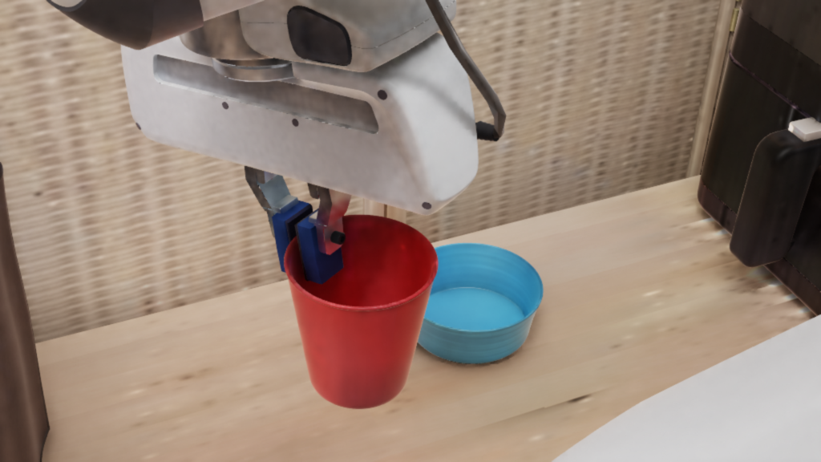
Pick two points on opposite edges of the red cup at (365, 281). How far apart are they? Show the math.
True size ≈ 10.0 cm
Opposite edges: (350, 215), (392, 399)
Apparent size = √((392 - 350)² + (399 - 215)²) = 189 px
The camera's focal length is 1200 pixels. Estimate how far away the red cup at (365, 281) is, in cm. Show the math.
Depth = focal length · true size / apparent size = 1200 · 10.0 / 189 = 63.5 cm
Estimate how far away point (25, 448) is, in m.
0.82
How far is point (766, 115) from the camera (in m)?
1.03
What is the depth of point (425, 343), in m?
0.98
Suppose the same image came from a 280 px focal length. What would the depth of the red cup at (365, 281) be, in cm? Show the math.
Depth = focal length · true size / apparent size = 280 · 10.0 / 189 = 14.8 cm
